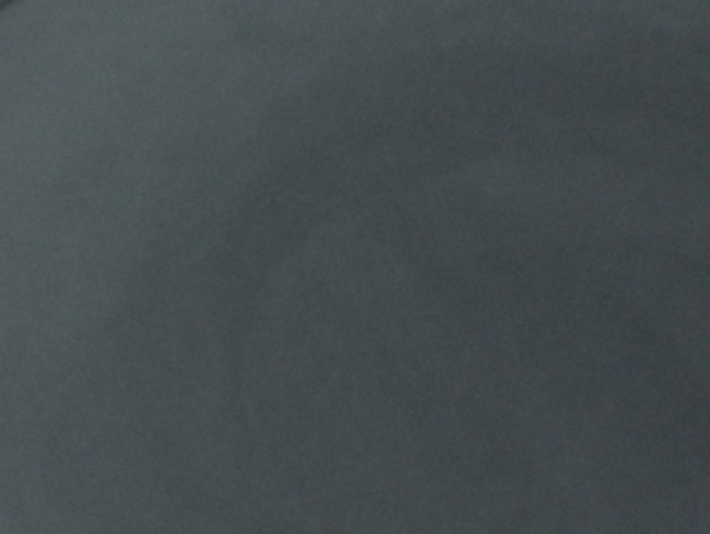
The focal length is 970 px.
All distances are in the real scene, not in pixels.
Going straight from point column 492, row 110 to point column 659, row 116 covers 3 centimetres.
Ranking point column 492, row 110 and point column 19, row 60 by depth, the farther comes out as point column 492, row 110.
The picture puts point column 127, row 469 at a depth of 15 centimetres.
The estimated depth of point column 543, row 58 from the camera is 22 centimetres.
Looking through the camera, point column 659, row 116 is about 21 centimetres away.
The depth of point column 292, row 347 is 18 centimetres.
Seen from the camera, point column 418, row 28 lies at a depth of 22 centimetres.
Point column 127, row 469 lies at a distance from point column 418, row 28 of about 12 centimetres.
